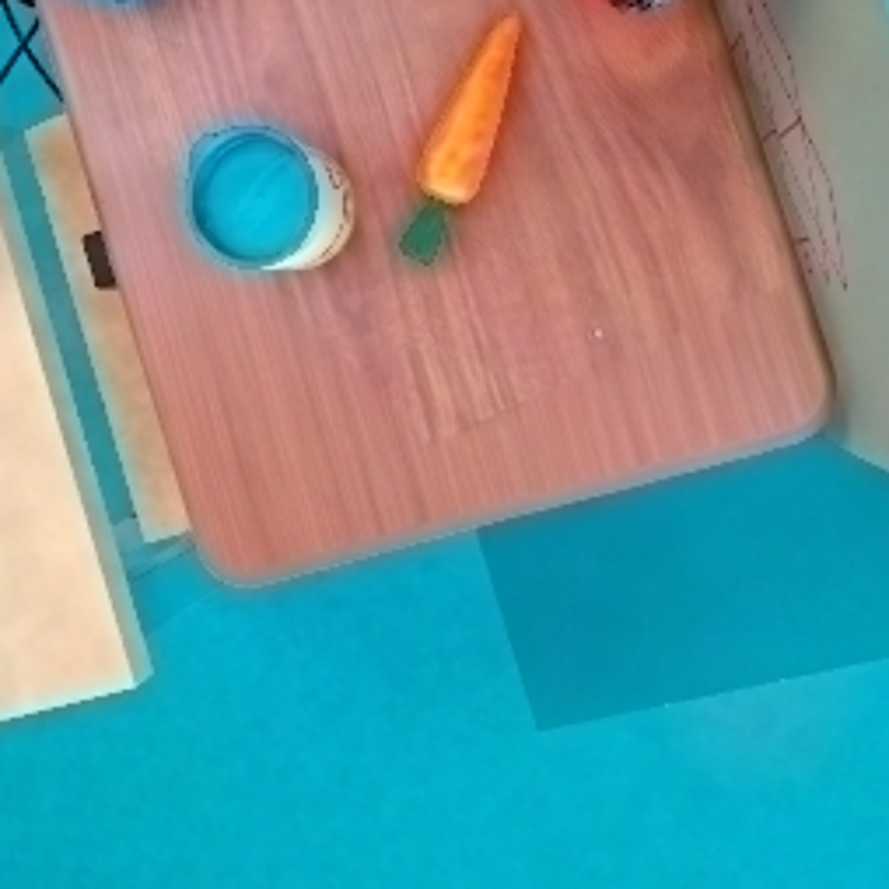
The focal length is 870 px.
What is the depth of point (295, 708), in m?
1.21
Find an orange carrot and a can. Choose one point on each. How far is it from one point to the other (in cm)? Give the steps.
Orange carrot: pixel (488, 85), depth ~ 40.0 cm
Can: pixel (330, 173), depth ~ 40.8 cm
Gap in the image plane ~ 8.4 cm
Depth gap = 40.8 - 40.0 = 0.8 cm
Distance = sqrt(gap in the image plane**2 + depth gap**2) = sqrt(8.4**2 + 0.8**2) = 8.4 cm
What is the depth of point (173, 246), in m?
0.46
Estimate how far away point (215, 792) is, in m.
1.24
